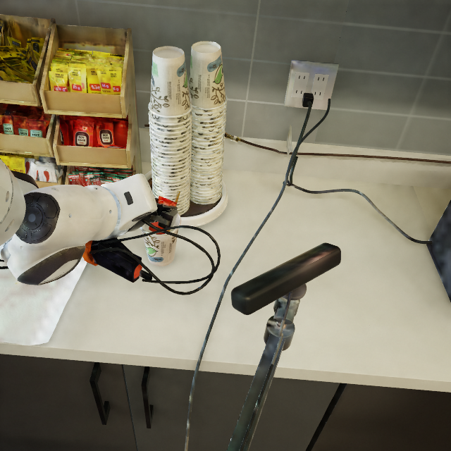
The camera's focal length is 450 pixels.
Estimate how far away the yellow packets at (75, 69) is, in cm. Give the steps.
Real size ≈ 14.2 cm
Opposite edges: (50, 67), (121, 75)
Size in pixels = √((121 − 50)² + (75 − 67)²) = 71 px
Depth = focal length × real size ÷ size in pixels = 450 × 14.2 ÷ 71 = 90.0 cm
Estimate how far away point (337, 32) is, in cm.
100.9
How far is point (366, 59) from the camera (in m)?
1.047
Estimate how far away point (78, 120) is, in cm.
101.9
